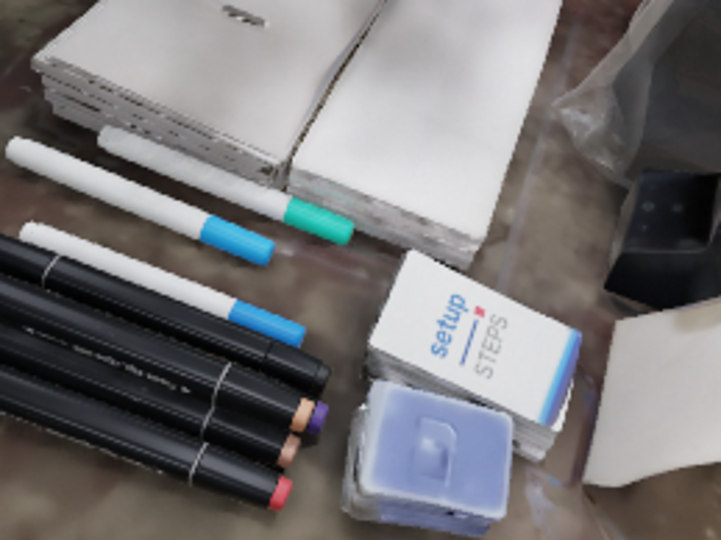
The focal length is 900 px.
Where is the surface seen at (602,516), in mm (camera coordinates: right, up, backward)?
(105, -107, -382)

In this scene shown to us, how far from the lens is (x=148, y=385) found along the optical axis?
0.362m

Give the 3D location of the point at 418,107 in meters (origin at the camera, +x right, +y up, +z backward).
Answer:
(0.031, 0.085, -0.469)

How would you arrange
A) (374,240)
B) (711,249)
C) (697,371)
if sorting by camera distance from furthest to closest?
(374,240)
(711,249)
(697,371)

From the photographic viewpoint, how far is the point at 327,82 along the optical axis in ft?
1.501

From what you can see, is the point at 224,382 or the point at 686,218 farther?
the point at 686,218

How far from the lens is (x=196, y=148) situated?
0.436 m

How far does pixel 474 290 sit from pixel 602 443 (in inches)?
3.52

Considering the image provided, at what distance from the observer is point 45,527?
1.117 feet

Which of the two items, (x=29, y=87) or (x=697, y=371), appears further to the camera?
(x=29, y=87)

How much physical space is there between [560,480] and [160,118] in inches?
9.57

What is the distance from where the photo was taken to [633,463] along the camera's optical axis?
1.193 ft

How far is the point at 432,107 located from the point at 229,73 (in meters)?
0.104

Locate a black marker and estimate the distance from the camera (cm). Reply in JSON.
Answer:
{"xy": [185, 368], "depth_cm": 35.2}

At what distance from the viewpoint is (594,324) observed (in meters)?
0.443

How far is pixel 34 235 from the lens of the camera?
0.398m

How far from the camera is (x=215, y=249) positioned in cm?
42.6

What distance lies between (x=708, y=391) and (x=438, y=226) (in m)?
0.145
